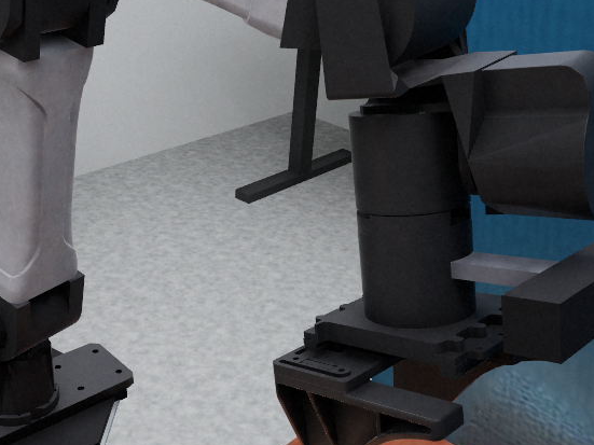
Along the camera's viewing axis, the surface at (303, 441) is 43.2 cm out.
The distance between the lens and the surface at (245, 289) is 244.1 cm.
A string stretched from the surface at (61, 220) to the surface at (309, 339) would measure 26.0 cm.
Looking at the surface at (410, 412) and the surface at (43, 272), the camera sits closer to the surface at (410, 412).
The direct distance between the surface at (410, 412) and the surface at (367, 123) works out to 13.3 cm.
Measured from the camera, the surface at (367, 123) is 38.0 cm away.
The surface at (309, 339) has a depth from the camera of 41.7 cm.
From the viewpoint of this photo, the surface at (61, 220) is 59.5 cm away.
